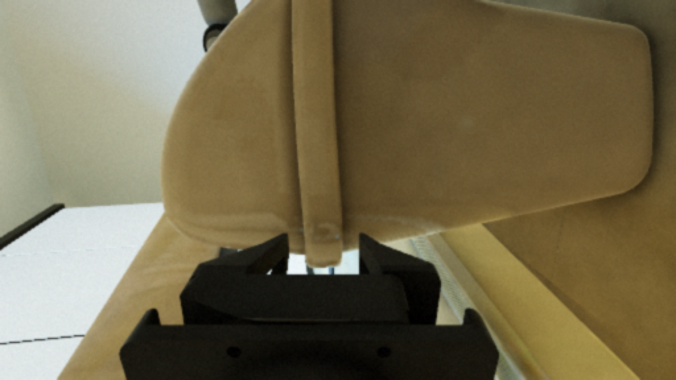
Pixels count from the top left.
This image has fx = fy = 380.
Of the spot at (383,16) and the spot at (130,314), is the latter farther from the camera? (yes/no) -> yes
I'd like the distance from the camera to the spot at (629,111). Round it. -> 27 cm
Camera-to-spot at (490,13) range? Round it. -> 24 cm
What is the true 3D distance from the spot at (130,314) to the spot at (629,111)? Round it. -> 53 cm
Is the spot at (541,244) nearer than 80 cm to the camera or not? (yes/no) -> yes
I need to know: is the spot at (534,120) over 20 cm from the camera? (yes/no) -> yes
